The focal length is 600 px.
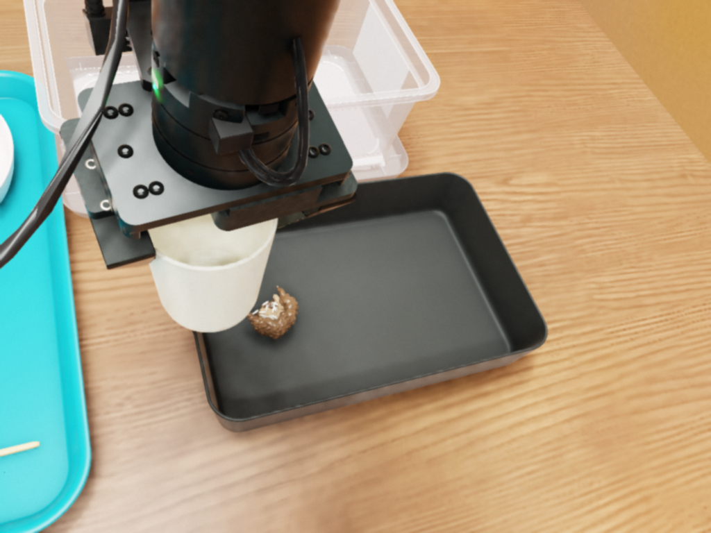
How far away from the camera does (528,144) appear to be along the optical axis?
652 millimetres

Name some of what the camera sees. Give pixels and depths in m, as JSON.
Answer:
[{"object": "brown food scrap", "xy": [265, 320], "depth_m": 0.443}]

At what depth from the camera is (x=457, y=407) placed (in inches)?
18.23

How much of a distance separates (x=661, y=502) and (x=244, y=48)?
0.46m

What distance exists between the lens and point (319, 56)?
197 millimetres

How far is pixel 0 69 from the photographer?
1.850 ft

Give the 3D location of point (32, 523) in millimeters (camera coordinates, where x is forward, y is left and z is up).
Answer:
(345, 187, -149)

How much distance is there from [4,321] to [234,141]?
318 mm

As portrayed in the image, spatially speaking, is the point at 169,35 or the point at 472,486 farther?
the point at 472,486

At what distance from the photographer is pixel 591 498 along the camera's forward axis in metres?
0.44

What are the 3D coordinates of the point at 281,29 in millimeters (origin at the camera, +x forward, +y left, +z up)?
(167, 21, 66)

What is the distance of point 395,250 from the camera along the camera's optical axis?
53.3 cm

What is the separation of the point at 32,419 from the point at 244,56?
1.078 feet

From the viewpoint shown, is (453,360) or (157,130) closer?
(157,130)

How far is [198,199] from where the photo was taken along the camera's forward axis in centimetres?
23.9

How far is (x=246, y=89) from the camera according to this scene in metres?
0.19

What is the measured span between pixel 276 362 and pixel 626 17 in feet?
2.15

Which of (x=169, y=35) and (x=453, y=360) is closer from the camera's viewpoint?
(x=169, y=35)
